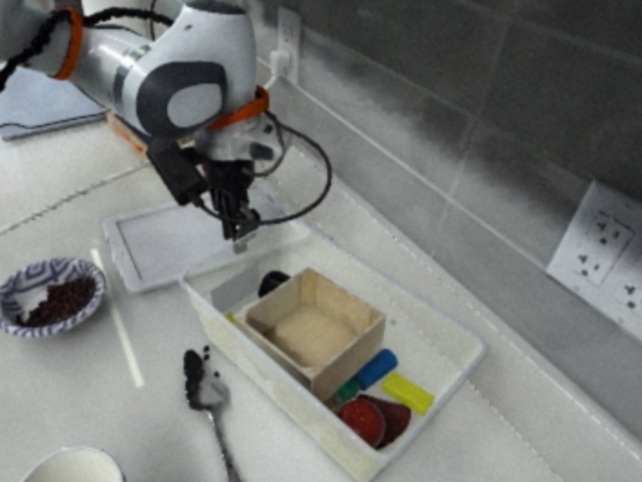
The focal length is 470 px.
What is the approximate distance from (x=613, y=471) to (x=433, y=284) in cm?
26.9

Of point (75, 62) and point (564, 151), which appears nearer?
point (564, 151)

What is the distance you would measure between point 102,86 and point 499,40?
16.40 inches

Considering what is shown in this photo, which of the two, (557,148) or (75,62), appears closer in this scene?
(557,148)

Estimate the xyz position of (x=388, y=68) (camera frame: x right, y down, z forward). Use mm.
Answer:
(86, -226, 629)

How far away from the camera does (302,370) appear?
1.671ft

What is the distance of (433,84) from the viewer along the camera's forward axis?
57.2 cm

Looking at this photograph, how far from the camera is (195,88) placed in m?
0.487

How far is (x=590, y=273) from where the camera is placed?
1.537 feet

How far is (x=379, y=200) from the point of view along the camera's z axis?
730mm

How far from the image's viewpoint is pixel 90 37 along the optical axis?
1.665 feet

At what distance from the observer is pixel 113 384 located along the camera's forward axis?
1.921 feet

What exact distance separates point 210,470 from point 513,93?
512 mm

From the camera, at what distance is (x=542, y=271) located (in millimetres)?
520

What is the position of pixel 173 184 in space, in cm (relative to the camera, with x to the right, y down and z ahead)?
(-18.0, -6.9, 56.3)

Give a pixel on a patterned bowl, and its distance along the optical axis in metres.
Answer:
[6, 310], 0.626 metres

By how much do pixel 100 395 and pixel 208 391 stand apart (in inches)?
5.35

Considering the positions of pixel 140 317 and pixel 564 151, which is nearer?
pixel 564 151
